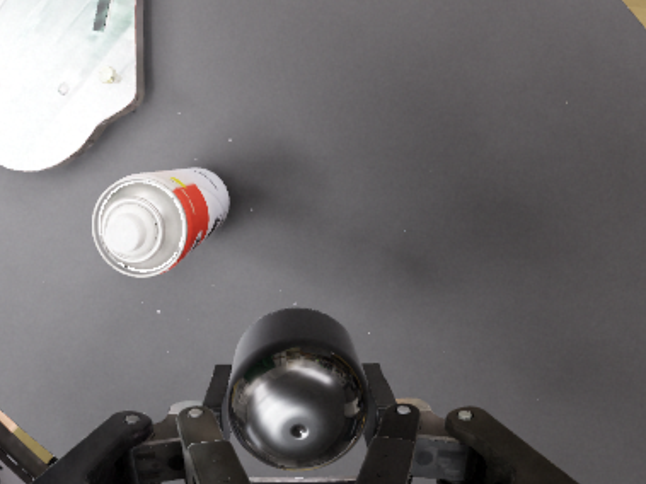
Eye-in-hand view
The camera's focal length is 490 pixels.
What distance separates the cylindrical container at (167, 217) from the black lid at (312, 360)?
A: 18.9 cm
B: 11.0 cm
C: 32.4 cm
D: 55.5 cm
Answer: B
need distance the plate at (28, 16) to the spot at pixel (287, 130)
A: 23.5 cm
B: 37.3 cm
Answer: A
checking depth order, the cylindrical container at (167, 217) or the plate at (28, 16) nearer the camera?
A: the plate
B: the cylindrical container
Answer: B
If I'm looking through this camera, how far away is the black lid at (312, 360)?
A: 15.4 cm
B: 98.9 cm
C: 28.7 cm
D: 53.3 cm
Answer: A
distance from camera to the spot at pixel (287, 130)?
A: 36.0 cm
B: 265.1 cm
C: 136.2 cm
D: 70.0 cm
Answer: A
